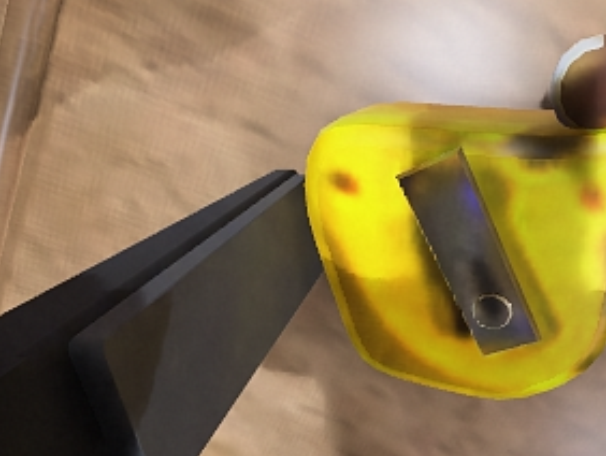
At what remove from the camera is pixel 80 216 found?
0.476ft

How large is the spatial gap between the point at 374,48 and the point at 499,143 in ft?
0.16

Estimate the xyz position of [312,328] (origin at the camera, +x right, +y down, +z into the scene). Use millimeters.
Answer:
(3, 26, 132)

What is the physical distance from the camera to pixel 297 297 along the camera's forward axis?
0.10 metres

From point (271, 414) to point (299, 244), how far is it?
6.5cm

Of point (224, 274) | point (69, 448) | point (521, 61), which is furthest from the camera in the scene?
point (521, 61)

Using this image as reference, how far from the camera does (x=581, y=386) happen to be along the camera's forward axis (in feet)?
0.37

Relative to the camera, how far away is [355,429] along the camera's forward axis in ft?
0.44

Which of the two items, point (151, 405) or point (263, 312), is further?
point (263, 312)

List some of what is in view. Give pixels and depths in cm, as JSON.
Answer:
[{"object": "yellow tape measure", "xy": [433, 207], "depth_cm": 8.0}]

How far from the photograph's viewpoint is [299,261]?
9.7cm

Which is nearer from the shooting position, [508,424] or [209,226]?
[209,226]

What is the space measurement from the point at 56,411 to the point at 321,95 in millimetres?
88

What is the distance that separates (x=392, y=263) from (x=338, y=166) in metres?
0.02

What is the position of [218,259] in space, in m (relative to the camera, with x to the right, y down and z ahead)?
(-0.009, 0.005, 0.069)

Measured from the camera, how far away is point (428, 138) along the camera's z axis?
0.264ft

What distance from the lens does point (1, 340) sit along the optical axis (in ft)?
0.17

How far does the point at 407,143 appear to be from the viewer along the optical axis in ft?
0.27
